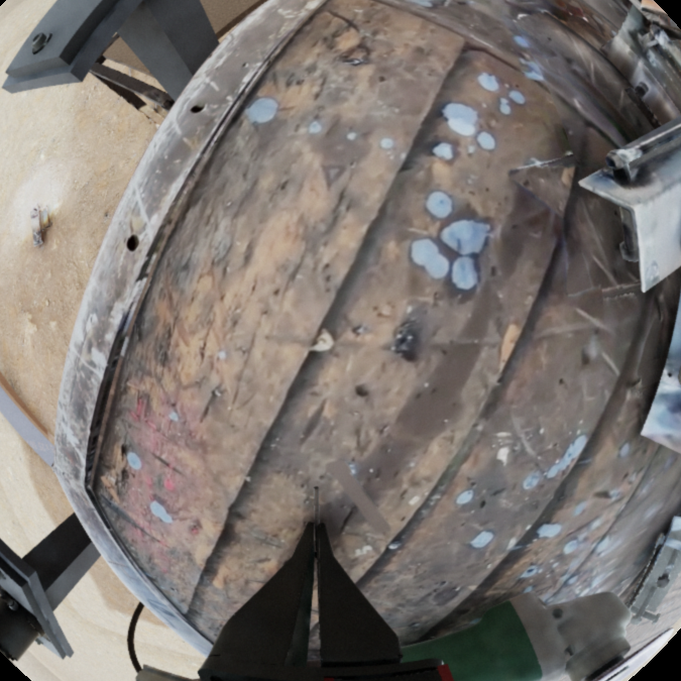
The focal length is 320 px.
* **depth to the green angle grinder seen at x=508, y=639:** 10 centimeters
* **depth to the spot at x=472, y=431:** 12 centimeters
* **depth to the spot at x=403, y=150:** 11 centimeters
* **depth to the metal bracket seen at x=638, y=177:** 8 centimeters
